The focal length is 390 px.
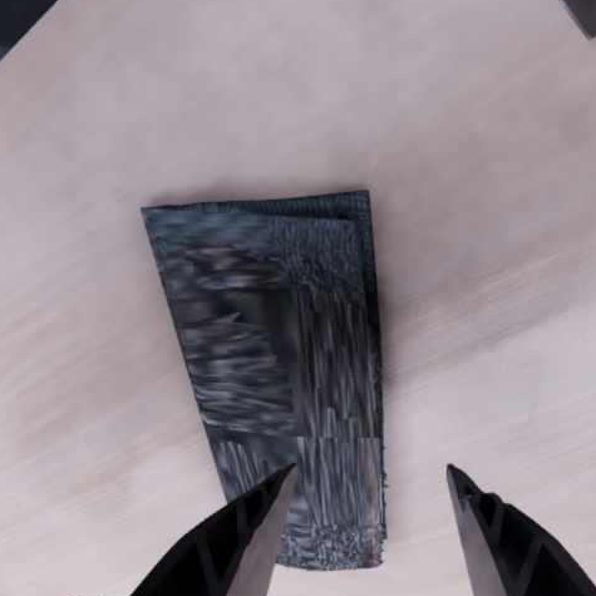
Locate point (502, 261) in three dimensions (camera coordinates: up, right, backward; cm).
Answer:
(1.0, 7.1, -12.1)

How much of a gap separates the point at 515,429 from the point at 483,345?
0.126ft

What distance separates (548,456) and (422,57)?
14.3cm

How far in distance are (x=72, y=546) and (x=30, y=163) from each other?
0.188m

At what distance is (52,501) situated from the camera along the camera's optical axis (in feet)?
0.699

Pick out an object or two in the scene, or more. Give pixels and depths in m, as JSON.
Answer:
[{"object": "grey folded cloth", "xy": [277, 331], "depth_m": 0.138}]

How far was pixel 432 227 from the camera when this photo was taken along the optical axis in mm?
127

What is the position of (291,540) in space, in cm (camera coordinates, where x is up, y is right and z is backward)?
(-11.0, 0.2, -16.0)

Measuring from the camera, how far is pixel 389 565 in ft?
0.537

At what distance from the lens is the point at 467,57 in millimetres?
115

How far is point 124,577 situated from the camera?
8.53 inches

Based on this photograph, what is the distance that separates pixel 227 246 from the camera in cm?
13.8

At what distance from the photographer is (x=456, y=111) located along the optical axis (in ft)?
0.389

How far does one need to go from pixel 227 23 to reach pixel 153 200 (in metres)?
0.056

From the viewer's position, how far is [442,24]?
116mm
